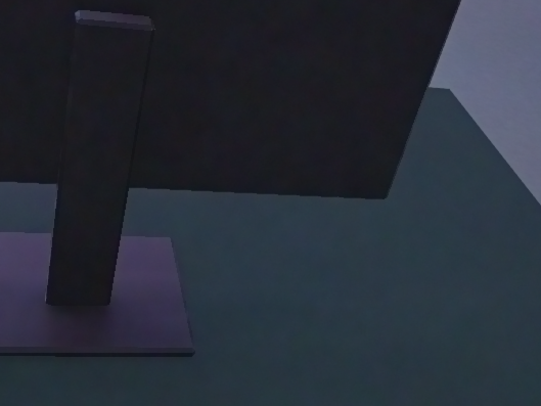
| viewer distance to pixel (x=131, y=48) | 70.2 centimetres |
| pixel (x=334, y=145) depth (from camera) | 83.1 centimetres |
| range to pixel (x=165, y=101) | 76.4 centimetres |
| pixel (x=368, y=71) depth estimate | 78.9 centimetres |
